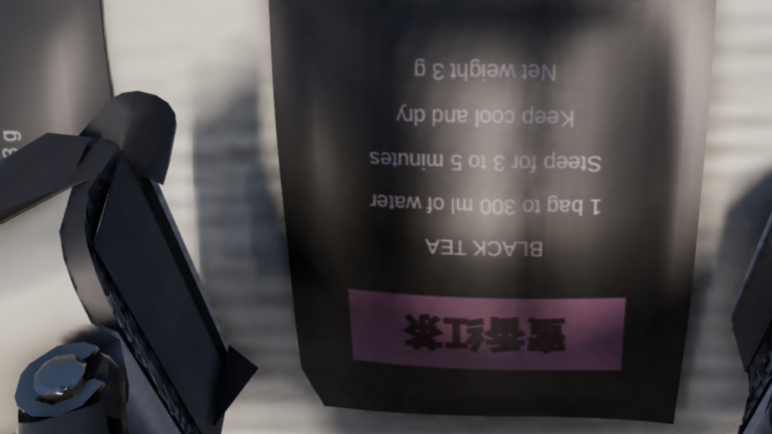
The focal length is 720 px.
Along the gripper's pointing direction, pixel x=52, y=59 lies ahead of the fingertips by 1.5 cm.
Measured sideways from the fingers, the position of pixel x=52, y=59 is 8.1 cm to the left.
